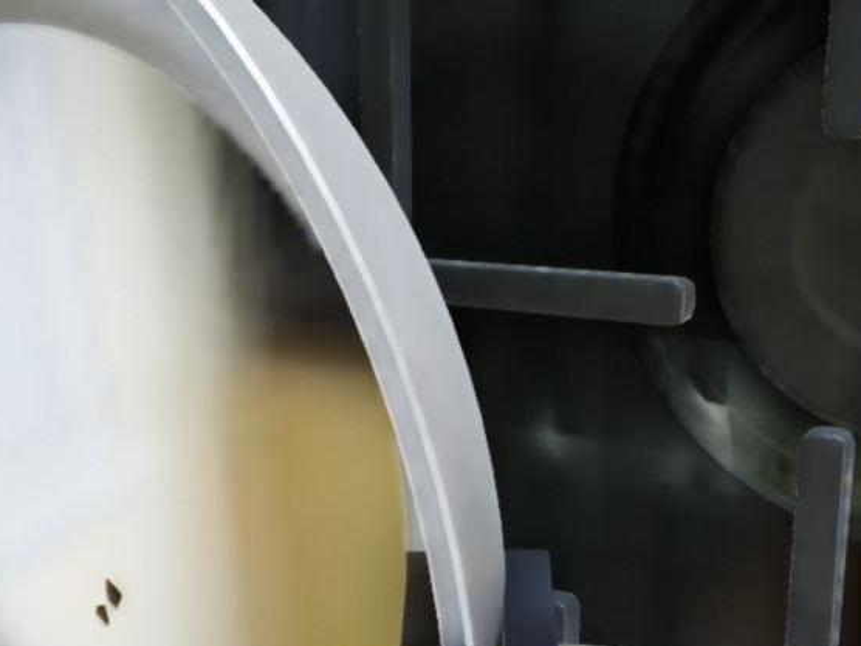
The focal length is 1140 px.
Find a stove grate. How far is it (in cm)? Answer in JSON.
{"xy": [813, 563], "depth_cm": 22.7}
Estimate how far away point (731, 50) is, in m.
0.252
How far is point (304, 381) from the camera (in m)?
0.210
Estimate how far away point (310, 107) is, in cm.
14.9
